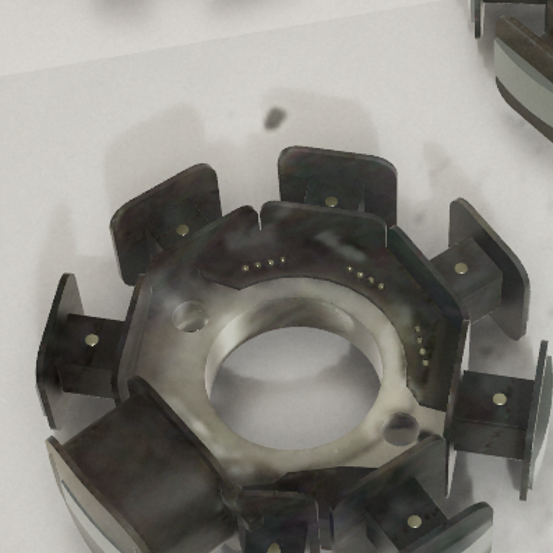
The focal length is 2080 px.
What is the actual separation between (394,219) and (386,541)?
2.69 inches

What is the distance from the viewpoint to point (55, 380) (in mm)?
353

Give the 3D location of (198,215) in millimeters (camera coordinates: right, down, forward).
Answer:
(-14, -11, 365)

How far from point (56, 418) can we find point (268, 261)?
1.78 inches

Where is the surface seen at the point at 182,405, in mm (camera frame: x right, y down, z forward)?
(-16, 21, 345)

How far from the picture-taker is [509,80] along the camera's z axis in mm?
381

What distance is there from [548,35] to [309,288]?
0.066m

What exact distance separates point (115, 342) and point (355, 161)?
0.173 ft

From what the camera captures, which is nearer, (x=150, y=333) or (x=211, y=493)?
(x=211, y=493)

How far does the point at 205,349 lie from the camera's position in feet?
1.151

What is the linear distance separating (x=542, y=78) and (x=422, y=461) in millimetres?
80

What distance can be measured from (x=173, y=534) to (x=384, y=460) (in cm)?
3.6

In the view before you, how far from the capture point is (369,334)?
0.352 meters

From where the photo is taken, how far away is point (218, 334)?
35.2 cm

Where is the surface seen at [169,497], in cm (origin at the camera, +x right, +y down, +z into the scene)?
(-1.7, 3.5, 32.9)

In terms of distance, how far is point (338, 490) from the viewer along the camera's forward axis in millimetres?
334

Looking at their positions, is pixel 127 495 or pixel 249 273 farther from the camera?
pixel 249 273

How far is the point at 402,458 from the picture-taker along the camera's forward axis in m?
0.327

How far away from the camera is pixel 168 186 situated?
361 millimetres

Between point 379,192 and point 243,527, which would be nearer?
point 243,527

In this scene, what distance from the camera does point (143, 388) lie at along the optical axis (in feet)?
1.106
